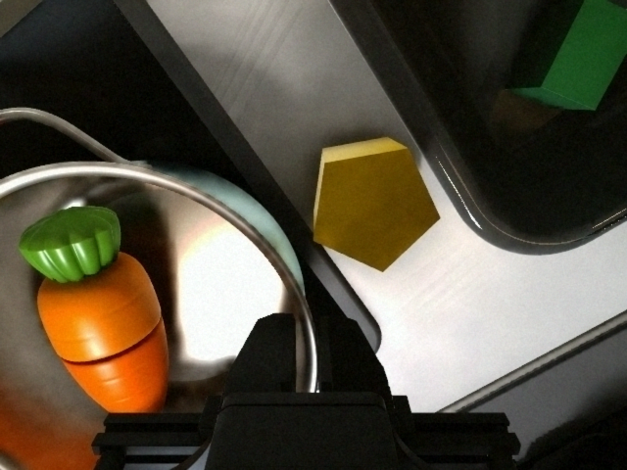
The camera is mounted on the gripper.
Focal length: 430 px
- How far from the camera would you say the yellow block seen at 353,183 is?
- The camera is 130 mm from the yellow block seen at 353,183.
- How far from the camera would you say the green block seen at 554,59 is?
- The camera is 176 mm from the green block seen at 554,59.
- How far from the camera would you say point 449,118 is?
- The camera is 211 mm from point 449,118.
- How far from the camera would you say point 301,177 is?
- The camera is 170 mm from point 301,177.
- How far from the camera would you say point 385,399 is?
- The camera is 101 mm from point 385,399.
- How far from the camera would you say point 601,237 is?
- The camera is 177 mm from point 601,237.
